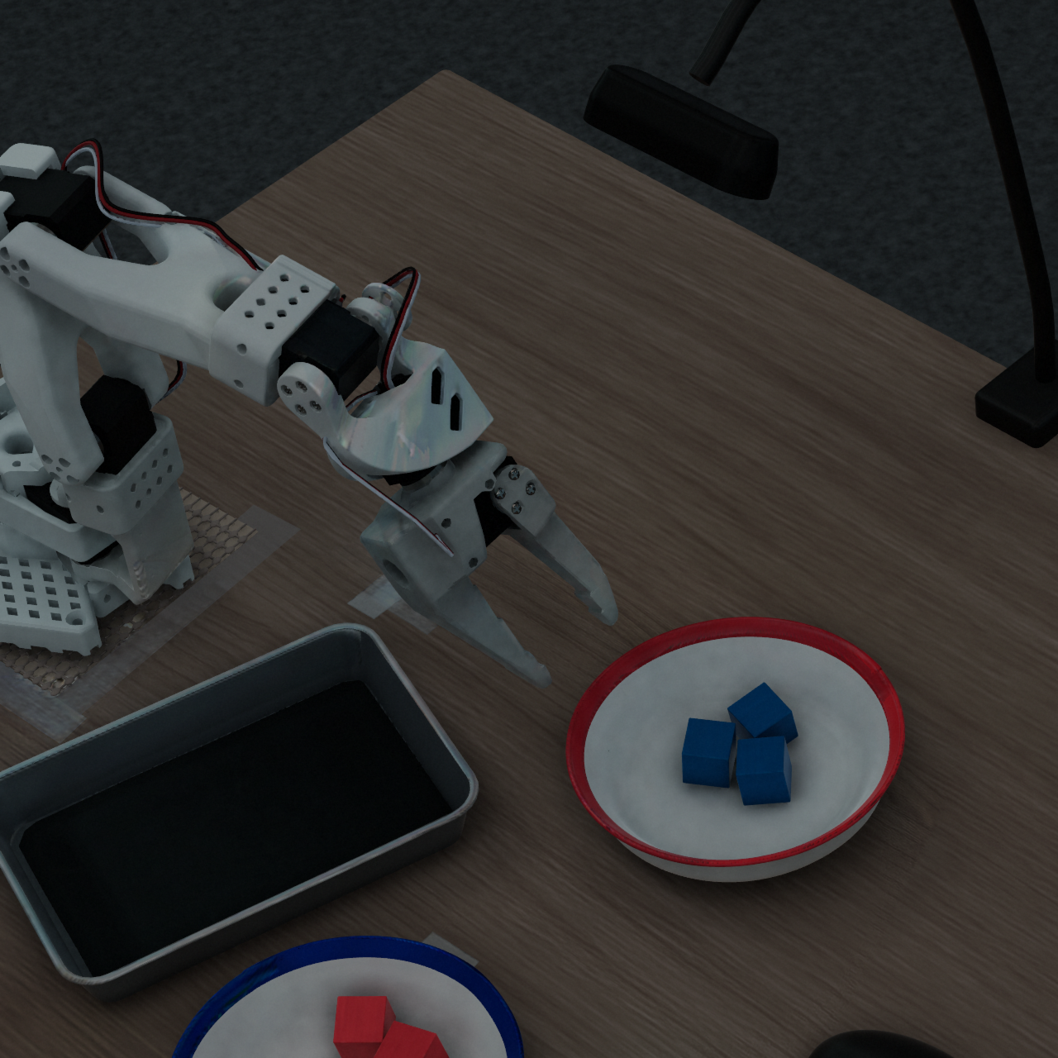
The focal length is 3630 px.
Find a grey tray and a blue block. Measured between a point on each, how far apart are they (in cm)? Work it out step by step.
Grey tray: at (445, 764), depth ≈ 156.0 cm
Blue block: at (715, 738), depth ≈ 154.0 cm
Offset across the image ≈ 11.6 cm
Depth offset = 156.0 − 154.0 = 2.0 cm
Total distance = √(offset across the image² + depth offset²) = √(11.6² + 2.0²) = 11.8 cm
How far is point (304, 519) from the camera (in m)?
1.711
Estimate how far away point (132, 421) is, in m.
1.581
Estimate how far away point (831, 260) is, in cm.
295.3
